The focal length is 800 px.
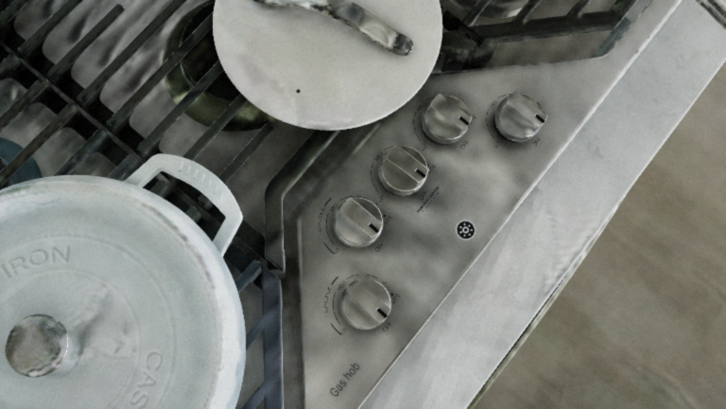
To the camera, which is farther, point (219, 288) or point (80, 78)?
point (80, 78)

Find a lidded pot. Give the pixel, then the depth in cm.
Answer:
(157, 164), 57.1 cm

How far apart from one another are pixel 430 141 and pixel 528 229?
120 millimetres

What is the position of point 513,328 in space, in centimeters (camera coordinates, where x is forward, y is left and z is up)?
(70.5, -13.3, -10.9)

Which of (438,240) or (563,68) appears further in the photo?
(563,68)

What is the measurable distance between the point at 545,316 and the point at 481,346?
1003mm

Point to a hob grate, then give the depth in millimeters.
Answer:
[111, 151], 704 millimeters

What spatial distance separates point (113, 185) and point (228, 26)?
216 millimetres

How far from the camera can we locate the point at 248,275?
65.9cm

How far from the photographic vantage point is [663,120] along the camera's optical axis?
0.762 m

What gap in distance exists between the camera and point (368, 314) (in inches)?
25.93

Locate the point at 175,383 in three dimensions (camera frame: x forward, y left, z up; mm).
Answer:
(519, 122, -116)

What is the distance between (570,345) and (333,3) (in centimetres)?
116.3

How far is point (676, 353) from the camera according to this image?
65.05 inches

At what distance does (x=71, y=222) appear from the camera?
1.778 feet

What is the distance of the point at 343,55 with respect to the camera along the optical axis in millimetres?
698

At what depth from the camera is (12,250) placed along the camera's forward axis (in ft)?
1.757

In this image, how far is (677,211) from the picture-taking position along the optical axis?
1.730 m

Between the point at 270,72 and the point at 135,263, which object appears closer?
the point at 135,263

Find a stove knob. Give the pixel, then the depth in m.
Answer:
(349, 218), 0.666 m
